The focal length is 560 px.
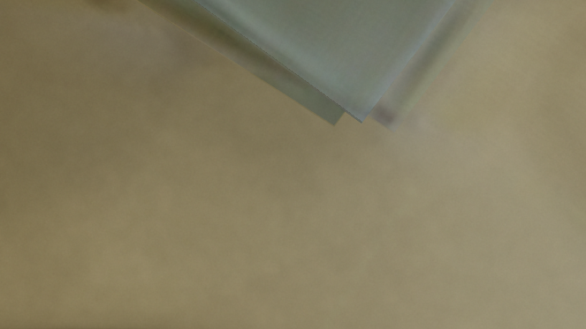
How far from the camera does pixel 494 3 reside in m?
0.154

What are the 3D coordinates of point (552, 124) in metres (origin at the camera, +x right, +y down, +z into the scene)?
(0.069, -0.011, 0.151)

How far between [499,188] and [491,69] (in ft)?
0.106

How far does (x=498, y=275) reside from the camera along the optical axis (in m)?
0.150

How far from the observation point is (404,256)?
15.2 cm

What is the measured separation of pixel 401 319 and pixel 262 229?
4.5 centimetres

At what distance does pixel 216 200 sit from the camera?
0.157m

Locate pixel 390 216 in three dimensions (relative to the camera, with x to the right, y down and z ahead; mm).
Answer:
(26, 14, 153)

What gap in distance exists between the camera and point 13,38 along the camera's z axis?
164mm

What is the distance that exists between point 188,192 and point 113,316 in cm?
4.1

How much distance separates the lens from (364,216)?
0.153m

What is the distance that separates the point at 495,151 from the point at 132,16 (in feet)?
0.358

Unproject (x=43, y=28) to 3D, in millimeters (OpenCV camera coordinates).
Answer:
(-74, -40, 164)

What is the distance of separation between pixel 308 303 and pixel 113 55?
9.0 centimetres

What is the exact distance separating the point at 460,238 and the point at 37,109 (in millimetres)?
126

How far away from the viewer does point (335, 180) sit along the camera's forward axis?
0.155 m

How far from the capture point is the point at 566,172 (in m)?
0.150

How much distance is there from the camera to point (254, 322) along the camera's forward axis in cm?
15.4
